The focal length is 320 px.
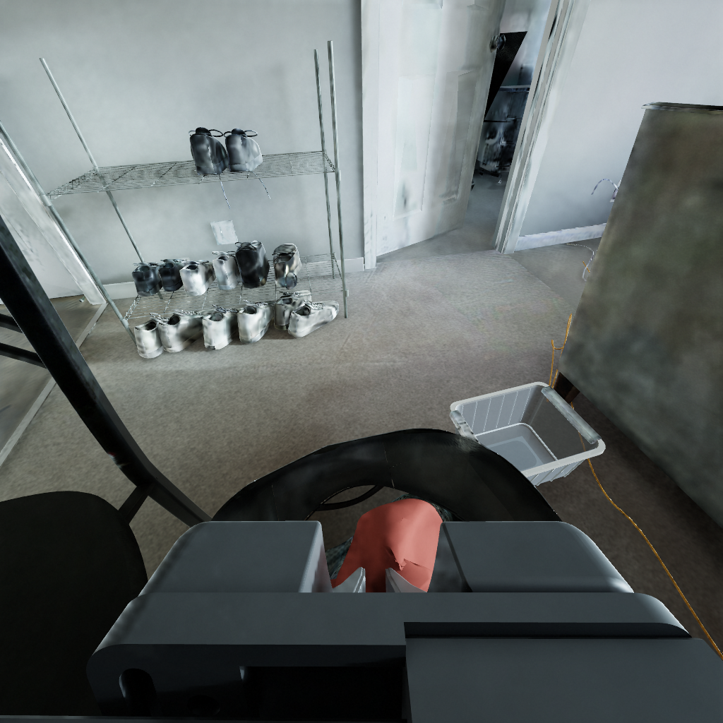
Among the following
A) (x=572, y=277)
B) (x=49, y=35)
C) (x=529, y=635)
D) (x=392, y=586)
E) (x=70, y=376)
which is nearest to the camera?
(x=529, y=635)

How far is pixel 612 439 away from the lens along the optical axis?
0.963m

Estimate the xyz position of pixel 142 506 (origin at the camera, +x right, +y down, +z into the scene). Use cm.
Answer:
(-58.4, 38.8, 85.5)

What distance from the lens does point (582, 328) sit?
86.5 centimetres

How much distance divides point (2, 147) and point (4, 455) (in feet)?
3.702

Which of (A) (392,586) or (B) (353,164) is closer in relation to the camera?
(A) (392,586)

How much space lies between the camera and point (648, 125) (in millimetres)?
569

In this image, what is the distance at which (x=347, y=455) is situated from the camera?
11.45 inches

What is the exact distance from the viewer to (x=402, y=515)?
0.511 feet

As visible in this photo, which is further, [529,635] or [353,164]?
[353,164]

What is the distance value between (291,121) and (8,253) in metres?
1.409

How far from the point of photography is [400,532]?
147 mm

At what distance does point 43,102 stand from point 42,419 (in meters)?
1.157

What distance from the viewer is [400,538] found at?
0.474 feet

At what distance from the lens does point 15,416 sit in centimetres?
110.0

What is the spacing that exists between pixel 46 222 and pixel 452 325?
71.06 inches

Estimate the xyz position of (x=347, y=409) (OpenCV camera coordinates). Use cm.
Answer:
(-4.9, 16.3, 107.9)
